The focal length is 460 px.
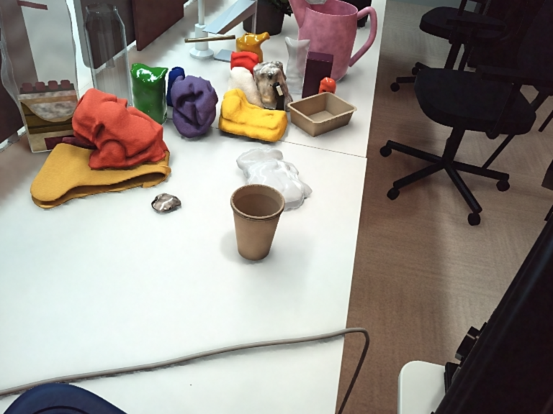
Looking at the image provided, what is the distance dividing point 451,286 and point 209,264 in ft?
4.28

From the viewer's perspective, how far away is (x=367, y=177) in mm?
2261

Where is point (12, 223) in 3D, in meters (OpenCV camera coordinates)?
(-0.430, 0.028, 0.754)

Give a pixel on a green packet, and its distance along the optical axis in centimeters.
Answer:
(150, 87), 96.1 centimeters

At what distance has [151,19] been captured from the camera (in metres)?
1.35

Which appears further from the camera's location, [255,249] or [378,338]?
[378,338]

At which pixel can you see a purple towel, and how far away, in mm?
[196, 113], 974 mm

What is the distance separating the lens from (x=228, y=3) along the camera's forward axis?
5.711 feet

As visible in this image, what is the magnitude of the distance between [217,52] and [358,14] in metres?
0.43

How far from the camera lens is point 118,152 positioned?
83.5 cm

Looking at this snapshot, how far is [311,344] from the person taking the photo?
2.069ft

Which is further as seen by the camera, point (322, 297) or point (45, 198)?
point (45, 198)

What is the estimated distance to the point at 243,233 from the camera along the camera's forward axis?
0.70 m

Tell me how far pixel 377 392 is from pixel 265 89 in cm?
95.2

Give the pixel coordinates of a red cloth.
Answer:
[94, 112]

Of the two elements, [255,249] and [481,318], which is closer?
[255,249]

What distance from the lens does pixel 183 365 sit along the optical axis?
1.934ft

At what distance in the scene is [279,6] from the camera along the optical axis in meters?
1.45

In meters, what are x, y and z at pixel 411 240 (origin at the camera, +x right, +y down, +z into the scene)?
(0.566, 0.140, 1.940)

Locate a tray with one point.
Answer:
(319, 120)

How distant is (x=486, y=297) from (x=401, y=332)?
0.40 m
